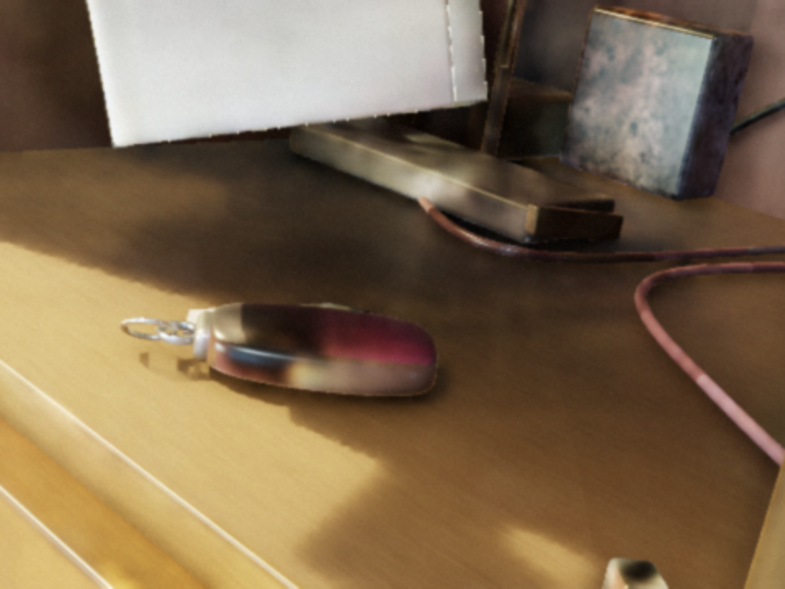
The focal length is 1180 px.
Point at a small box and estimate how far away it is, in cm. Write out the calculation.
Position in the image: (687, 103)
Edge pixels: (636, 188), (674, 17)
Apparent span = sqrt((674 - 636)**2 + (188 - 17)**2) = 175 px
Real span ~ 7.4 cm
Depth = focal length * real span / apparent span = 1180 * 7.4 / 175 = 49.9 cm
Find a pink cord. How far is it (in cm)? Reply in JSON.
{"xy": [599, 259], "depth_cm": 40.2}
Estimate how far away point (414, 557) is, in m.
0.210
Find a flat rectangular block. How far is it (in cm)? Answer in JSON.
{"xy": [360, 151], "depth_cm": 46.2}
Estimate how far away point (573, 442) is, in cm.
26.5
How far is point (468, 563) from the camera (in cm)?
21.0
